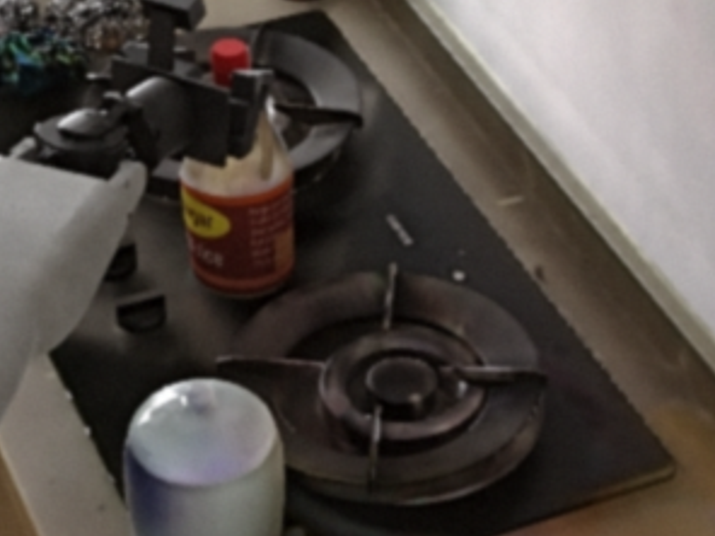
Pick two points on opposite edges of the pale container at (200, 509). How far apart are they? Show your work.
True size: about 11.3 cm
Edge pixels: (128, 516), (284, 503)
Size in pixels = sqrt((284 - 128)^2 + (516 - 503)^2) = 157 px
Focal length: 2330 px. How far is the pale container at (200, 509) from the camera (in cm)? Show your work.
Depth = focal length * true size / size in pixels = 2330 * 11.3 / 157 = 167.7 cm
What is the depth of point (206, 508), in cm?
164.3
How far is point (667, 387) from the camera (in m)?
1.905
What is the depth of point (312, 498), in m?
1.778
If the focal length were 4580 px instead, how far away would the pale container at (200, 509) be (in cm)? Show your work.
Depth = focal length * true size / size in pixels = 4580 * 11.3 / 157 = 329.6 cm
